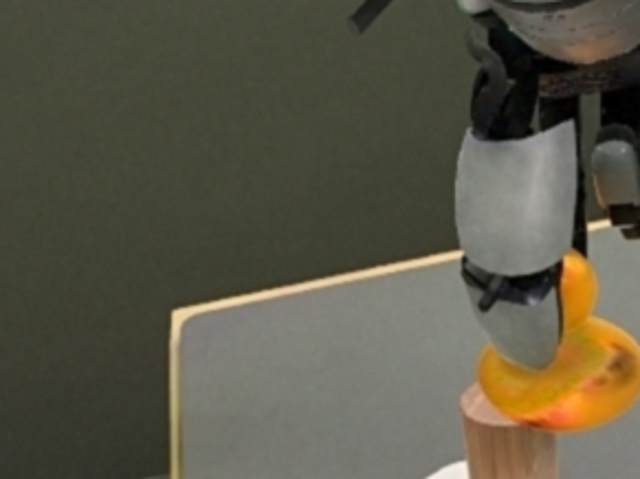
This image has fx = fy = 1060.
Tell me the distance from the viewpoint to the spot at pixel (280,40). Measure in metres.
1.85
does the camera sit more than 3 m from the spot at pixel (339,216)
No.
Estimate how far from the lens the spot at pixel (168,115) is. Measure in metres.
1.88
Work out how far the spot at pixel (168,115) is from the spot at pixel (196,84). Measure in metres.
0.08
